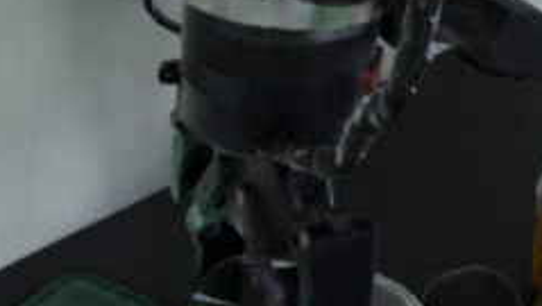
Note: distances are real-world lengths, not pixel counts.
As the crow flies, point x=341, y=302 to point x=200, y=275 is 12.4 centimetres.
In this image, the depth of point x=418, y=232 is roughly 87.8 centimetres.
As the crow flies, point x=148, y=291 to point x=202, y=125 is 32.4 centimetres.
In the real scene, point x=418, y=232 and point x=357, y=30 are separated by 38.3 centimetres, point to point.
